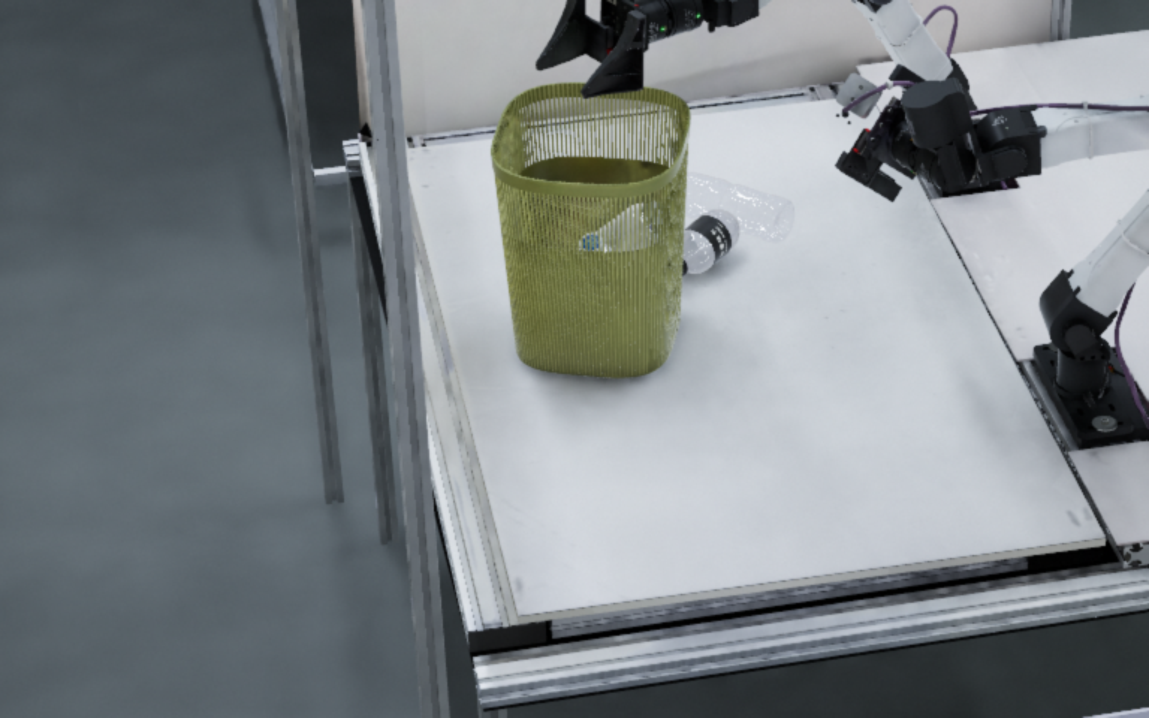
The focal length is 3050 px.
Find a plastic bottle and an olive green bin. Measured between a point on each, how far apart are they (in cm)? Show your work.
Plastic bottle: pixel (702, 255), depth ≈ 405.0 cm
Olive green bin: pixel (614, 302), depth ≈ 381.2 cm
Difference in the image plane ≈ 13.8 cm
Depth difference = 405.0 - 381.2 = 23.8 cm
Straight-line distance = sqrt(difference in the image plane^2 + depth difference^2) = sqrt(13.8^2 + 23.8^2) = 27.5 cm
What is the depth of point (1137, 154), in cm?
429.8
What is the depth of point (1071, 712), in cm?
447.4
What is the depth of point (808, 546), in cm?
358.1
